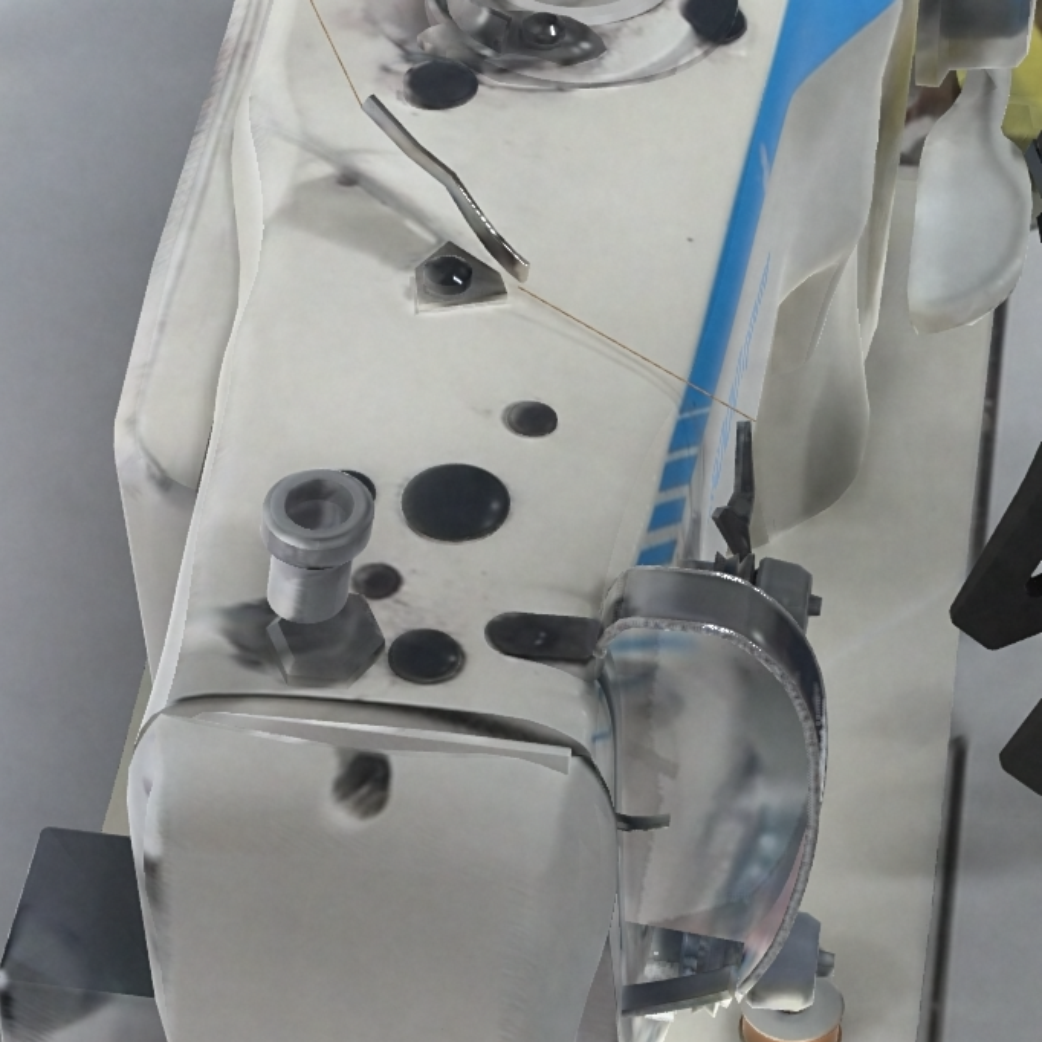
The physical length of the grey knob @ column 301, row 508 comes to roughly 2.4 cm.
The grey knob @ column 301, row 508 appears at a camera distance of 74.4 cm.
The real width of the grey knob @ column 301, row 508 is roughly 1.5 cm.
